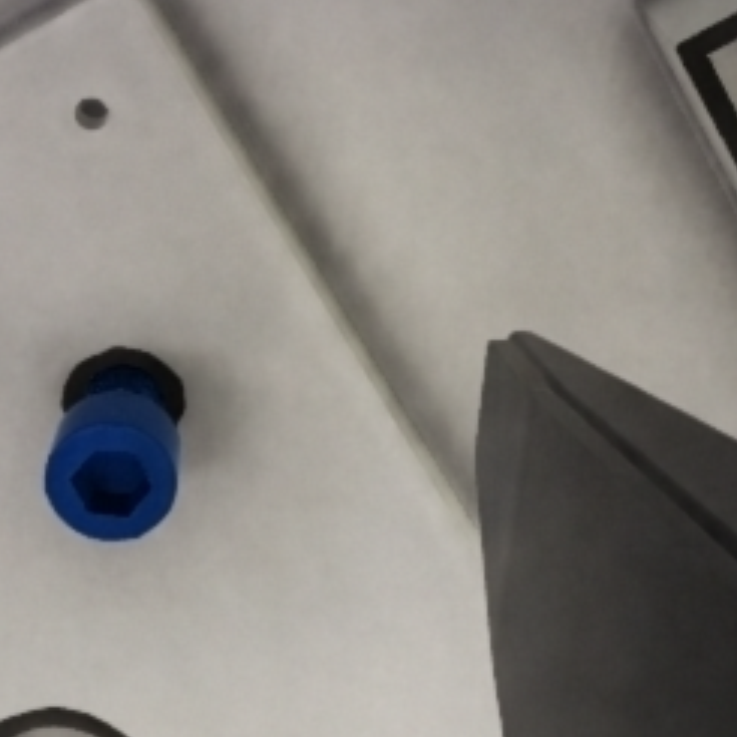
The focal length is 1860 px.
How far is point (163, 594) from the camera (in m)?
0.205
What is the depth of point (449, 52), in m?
0.196
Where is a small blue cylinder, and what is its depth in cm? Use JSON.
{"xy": [109, 452], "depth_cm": 18.5}
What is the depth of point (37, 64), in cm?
18.7
